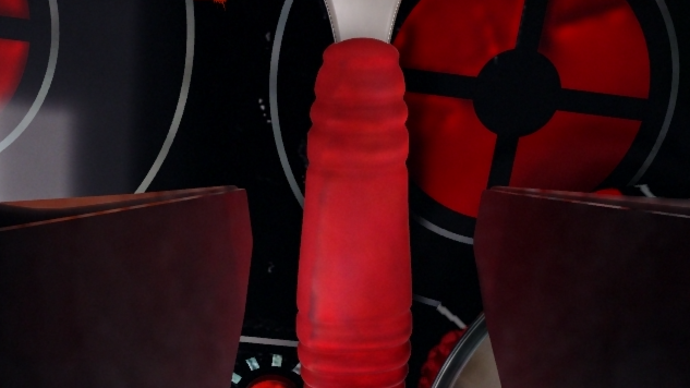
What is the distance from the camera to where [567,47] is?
0.137m

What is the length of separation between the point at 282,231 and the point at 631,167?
0.228 ft

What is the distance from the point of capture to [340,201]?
12.9cm

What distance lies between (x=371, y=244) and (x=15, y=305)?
0.097m

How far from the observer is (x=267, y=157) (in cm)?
14.0

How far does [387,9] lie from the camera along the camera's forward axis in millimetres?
128

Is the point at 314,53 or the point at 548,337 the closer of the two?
the point at 548,337

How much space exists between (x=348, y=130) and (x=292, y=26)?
0.073ft

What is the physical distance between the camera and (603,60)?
0.138m

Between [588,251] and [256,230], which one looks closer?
[588,251]

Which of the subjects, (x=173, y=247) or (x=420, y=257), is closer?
(x=173, y=247)

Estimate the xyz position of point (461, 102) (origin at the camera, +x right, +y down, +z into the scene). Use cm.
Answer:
(2.2, -1.7, 13.9)

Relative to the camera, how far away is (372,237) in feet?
0.431

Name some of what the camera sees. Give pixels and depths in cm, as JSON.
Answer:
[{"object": "fork", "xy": [354, 88], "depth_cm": 12.6}]

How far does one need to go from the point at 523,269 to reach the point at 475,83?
6.3 cm

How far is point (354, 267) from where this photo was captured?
13.3 cm

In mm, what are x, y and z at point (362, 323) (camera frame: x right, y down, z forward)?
(3, 24, 137)

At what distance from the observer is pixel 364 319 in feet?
0.448
